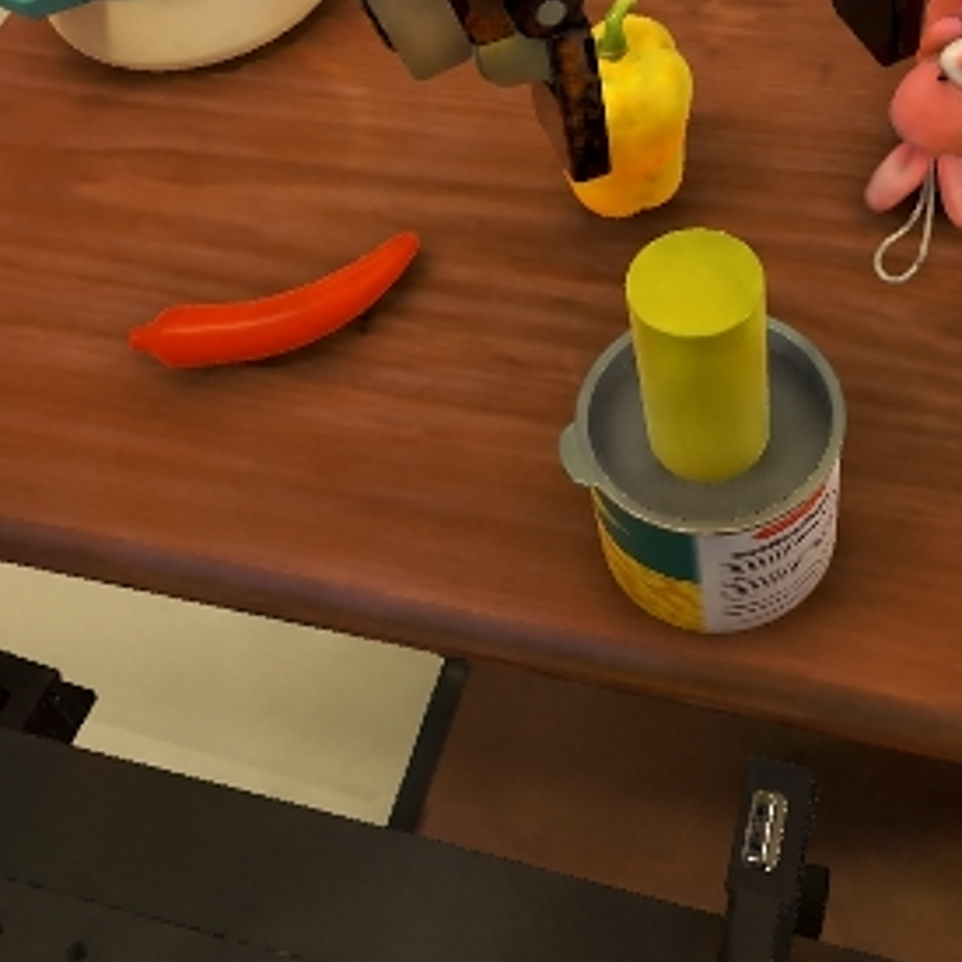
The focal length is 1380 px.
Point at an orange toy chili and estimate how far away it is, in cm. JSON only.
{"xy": [257, 327], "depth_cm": 41.7}
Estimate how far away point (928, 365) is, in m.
0.406
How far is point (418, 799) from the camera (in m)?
1.041
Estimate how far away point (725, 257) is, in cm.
29.7
